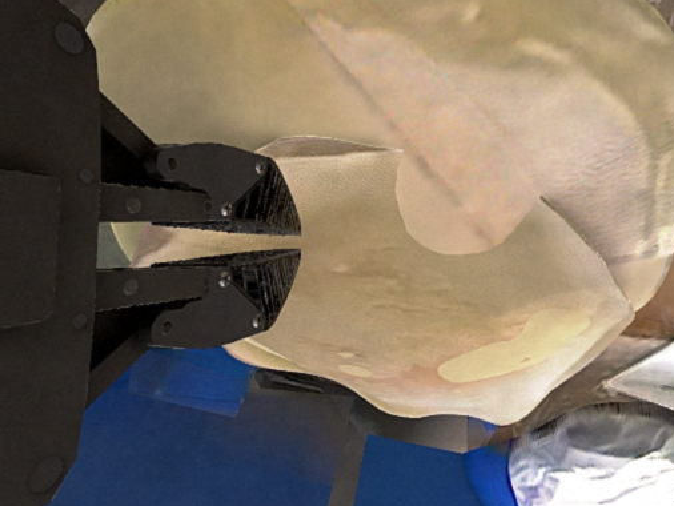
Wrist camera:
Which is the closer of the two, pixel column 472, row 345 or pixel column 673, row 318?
pixel column 472, row 345

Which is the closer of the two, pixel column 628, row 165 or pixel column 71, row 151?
pixel column 71, row 151

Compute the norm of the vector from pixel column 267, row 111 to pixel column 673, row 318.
67 centimetres

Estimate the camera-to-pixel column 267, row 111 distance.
22 centimetres

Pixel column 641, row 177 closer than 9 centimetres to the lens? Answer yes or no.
no

